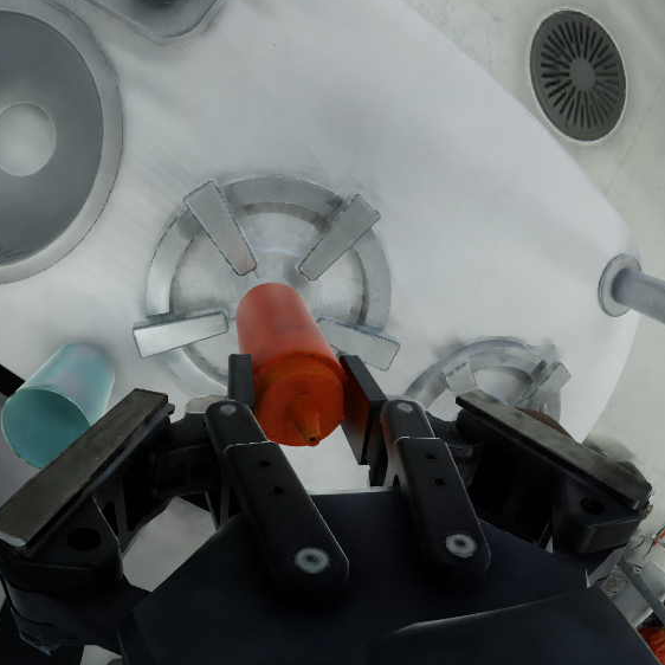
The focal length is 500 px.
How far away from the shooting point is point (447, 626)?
44mm

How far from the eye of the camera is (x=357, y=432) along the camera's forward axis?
0.151 meters

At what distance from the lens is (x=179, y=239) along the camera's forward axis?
0.235 meters

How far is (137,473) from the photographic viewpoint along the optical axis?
0.114 metres

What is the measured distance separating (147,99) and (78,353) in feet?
0.449

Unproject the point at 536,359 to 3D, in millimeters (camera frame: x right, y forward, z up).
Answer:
(133, 307, -19)

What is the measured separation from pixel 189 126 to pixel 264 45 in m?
0.057

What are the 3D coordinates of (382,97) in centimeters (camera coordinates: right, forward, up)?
(3.0, 24.2, 12.1)

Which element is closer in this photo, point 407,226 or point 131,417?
point 131,417

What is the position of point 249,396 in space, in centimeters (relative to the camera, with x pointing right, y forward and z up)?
(-2.3, 13.6, -1.8)

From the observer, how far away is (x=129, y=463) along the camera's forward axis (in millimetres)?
99

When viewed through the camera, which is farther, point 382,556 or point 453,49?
point 453,49

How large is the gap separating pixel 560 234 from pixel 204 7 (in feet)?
0.801

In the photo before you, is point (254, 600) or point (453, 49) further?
point (453, 49)

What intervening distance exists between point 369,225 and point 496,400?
0.425ft

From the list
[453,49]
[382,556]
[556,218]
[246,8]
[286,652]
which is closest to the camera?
[286,652]

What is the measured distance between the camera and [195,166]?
0.235 metres

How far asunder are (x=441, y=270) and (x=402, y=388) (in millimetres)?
75

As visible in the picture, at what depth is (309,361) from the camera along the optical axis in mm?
155

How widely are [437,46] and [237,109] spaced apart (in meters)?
0.116

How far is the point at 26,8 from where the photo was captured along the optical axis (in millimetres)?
181

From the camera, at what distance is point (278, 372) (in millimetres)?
152

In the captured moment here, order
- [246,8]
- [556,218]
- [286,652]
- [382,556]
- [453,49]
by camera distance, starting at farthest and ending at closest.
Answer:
[556,218] > [453,49] > [246,8] > [382,556] > [286,652]
